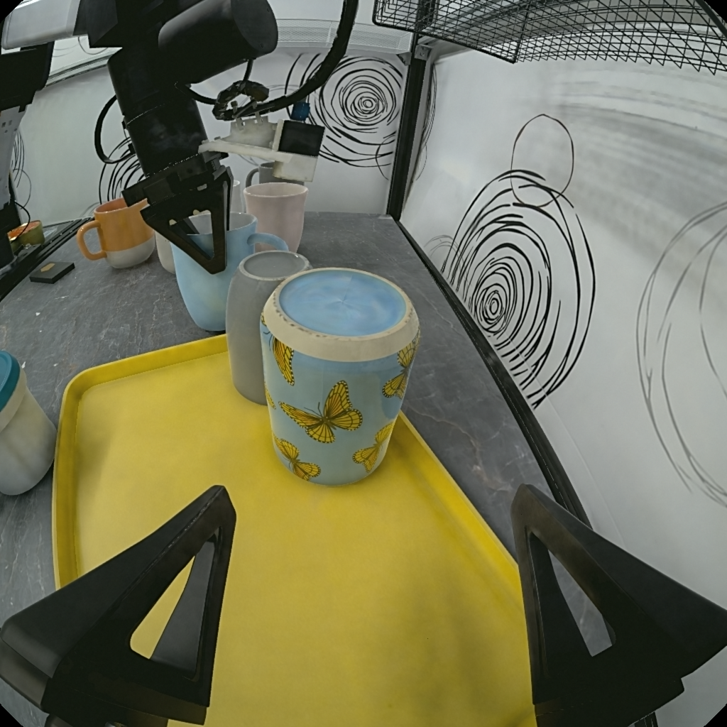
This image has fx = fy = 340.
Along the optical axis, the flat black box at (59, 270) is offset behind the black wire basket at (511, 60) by 16.0 cm.
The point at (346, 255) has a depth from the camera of 49.9 cm.
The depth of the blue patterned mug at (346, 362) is 14.7 cm.
